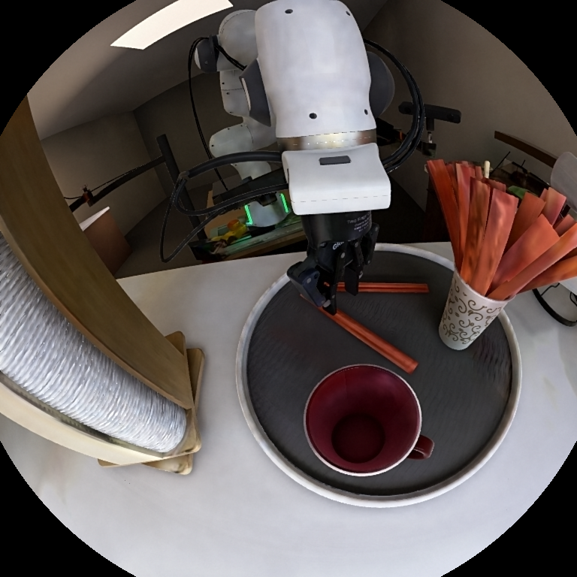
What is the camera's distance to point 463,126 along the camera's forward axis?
103.8 centimetres

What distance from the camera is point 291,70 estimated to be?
0.327 feet

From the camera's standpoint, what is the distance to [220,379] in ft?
1.062

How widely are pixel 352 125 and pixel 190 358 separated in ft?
1.275

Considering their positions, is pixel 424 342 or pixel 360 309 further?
pixel 360 309

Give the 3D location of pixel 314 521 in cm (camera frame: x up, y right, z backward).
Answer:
(-26.9, 3.0, -15.7)

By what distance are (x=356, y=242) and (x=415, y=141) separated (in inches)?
5.00

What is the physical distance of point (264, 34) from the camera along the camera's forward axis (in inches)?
3.33

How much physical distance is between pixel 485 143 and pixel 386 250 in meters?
1.525

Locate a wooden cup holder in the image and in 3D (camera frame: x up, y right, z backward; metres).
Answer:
(103,310), at (-0.021, -0.180, -0.165)

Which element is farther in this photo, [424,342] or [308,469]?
[424,342]

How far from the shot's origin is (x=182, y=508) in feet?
0.574

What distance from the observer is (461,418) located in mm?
184

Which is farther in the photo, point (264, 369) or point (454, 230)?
point (264, 369)

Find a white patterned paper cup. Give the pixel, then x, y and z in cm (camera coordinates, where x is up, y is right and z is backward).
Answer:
(456, 326), at (-4.8, 21.2, -22.6)

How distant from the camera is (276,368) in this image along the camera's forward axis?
29.8 cm

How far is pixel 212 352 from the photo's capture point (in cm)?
36.4

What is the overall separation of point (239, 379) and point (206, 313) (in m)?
0.199

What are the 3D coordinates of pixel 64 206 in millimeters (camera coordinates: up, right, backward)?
(79, -217, -129)

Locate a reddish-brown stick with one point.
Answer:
(399, 357)
